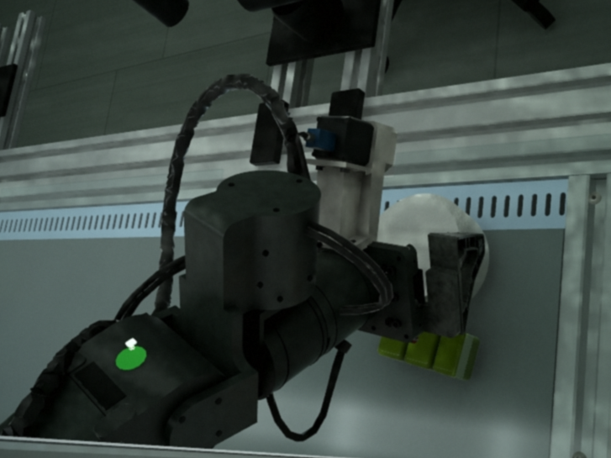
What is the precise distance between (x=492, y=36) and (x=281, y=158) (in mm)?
950

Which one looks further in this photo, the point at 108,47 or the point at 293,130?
the point at 108,47

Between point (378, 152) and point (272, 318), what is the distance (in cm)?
13.4

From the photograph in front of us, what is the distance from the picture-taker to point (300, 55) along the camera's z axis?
0.775m

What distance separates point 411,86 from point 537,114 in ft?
3.467

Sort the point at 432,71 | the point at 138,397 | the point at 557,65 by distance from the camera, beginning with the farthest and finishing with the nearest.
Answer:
the point at 432,71 > the point at 557,65 > the point at 138,397

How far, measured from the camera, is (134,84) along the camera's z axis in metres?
2.228

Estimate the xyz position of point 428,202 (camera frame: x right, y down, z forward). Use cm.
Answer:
(9.2, -2.0, 58.1)

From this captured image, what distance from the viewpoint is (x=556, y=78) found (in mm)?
613

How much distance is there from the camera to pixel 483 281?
0.586 metres

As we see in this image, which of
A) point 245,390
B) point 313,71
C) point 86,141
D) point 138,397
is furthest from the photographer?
point 313,71

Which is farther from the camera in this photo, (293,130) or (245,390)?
(293,130)

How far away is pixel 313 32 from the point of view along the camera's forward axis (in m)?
0.749

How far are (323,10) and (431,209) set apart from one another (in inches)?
10.28

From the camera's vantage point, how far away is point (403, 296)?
19.29 inches

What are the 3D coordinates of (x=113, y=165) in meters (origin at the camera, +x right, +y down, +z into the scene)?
(-0.230, -0.076, 0.924)

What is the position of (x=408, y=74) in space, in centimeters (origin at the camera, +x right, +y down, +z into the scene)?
(22.1, -33.3, 166.2)

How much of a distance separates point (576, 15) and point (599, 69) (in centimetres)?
96.0

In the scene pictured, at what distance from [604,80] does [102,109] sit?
1.898 m

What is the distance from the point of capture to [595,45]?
142.6 cm

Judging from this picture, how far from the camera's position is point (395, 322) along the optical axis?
1.634ft

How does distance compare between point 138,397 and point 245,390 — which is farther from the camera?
point 245,390

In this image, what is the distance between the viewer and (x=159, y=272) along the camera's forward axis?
1.490ft
